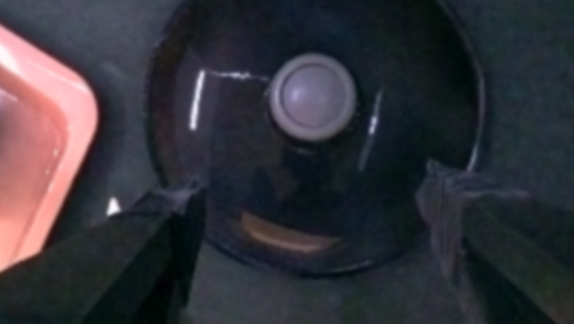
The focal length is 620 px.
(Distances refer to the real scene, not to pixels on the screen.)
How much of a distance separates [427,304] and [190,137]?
99mm

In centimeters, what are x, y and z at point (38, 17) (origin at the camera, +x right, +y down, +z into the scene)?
(-9.1, -5.3, 22.6)

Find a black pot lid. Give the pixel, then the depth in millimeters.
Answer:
(331, 30), 206 millimeters

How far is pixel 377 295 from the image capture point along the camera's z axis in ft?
0.704

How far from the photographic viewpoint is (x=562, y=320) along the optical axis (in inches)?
3.44

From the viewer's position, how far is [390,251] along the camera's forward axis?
209mm

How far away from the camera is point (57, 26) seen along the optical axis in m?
0.226

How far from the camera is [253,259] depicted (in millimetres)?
211

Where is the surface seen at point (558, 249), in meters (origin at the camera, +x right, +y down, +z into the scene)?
(0.040, 0.013, 0.091)

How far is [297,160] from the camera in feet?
0.663

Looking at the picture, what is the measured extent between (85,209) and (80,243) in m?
0.121

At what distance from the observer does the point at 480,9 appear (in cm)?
22.3

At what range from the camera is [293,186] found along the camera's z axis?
202 millimetres
